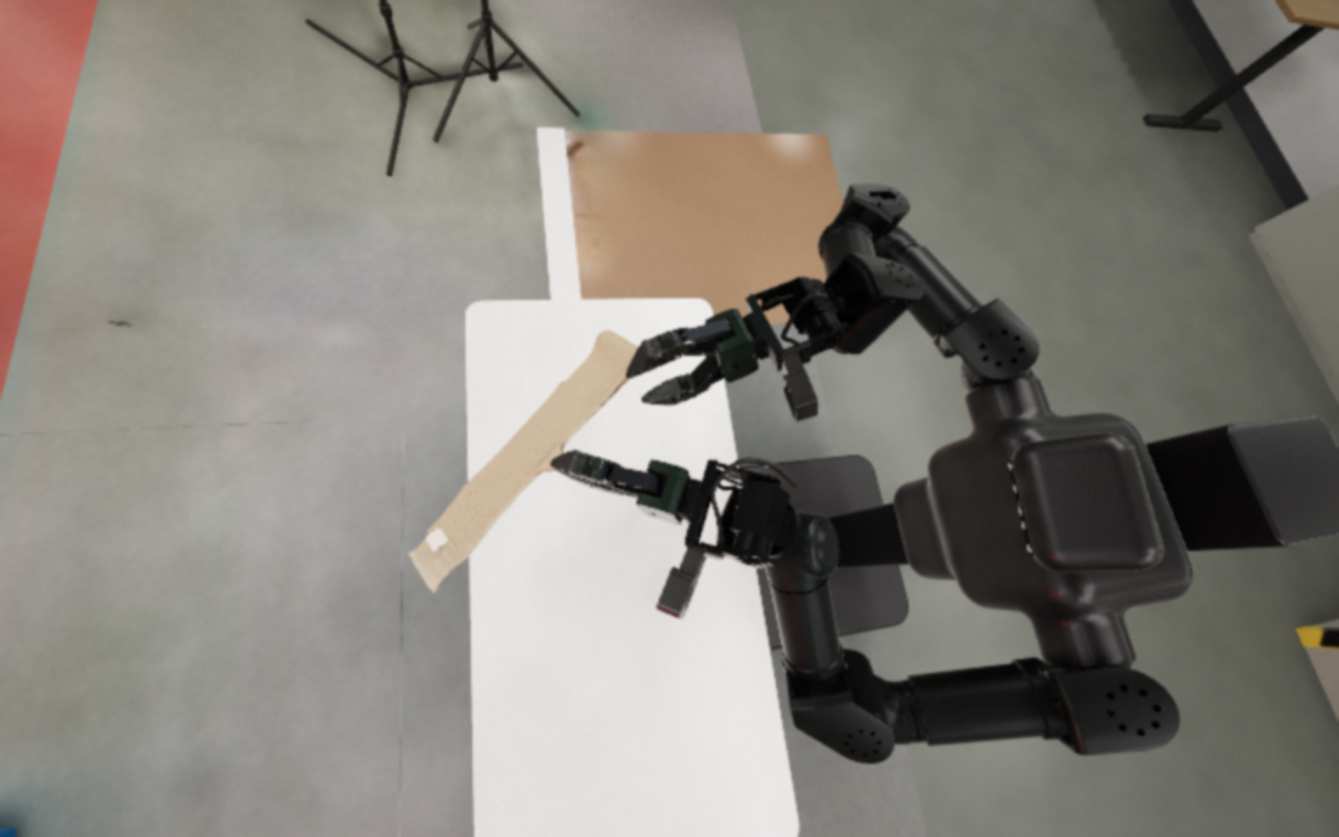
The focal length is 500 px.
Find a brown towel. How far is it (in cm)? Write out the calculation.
Location: (539, 443)
Opposite edges: (422, 575), (631, 342)
Span in the image = √((631 - 422)² + (575 - 342)²) = 313 px
Actual span ≈ 40.0 cm
Distance = focal length · actual span / span in the image = 500 · 40.0 / 313 = 63.9 cm
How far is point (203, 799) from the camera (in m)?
1.414
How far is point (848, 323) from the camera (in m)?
0.631
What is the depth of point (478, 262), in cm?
207.3
